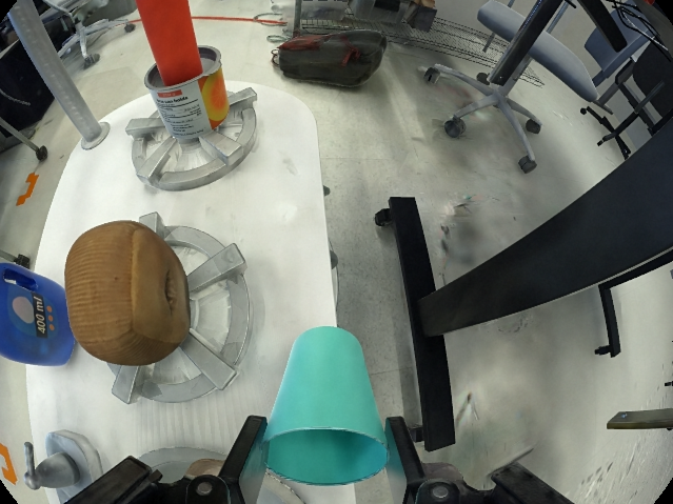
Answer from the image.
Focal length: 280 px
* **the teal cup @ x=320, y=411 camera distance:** 82 millimeters
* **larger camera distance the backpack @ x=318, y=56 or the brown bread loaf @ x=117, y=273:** the backpack
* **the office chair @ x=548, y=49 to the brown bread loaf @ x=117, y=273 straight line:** 1055 millimeters
